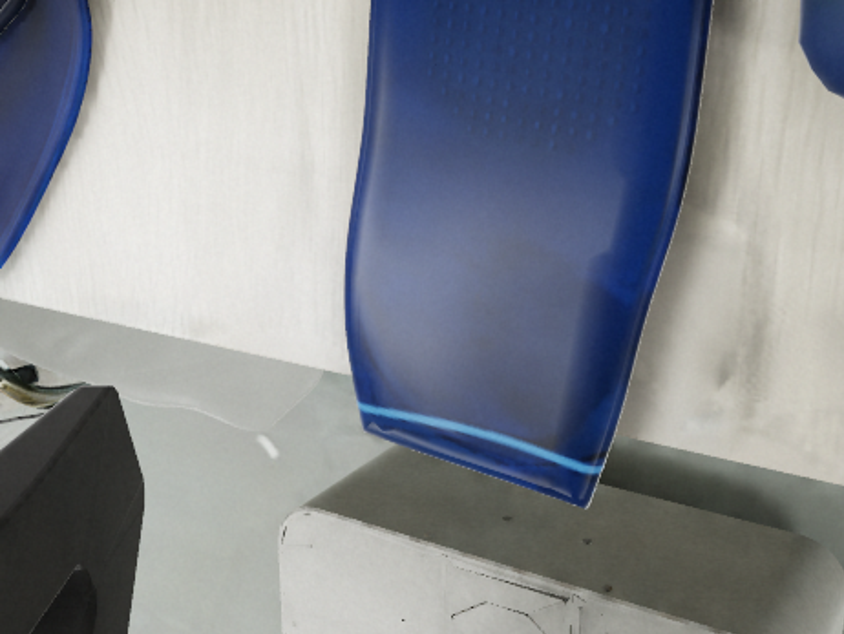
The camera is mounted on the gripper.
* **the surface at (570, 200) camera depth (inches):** 10.5
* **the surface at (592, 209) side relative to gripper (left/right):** right
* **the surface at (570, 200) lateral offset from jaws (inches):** right by 0.8
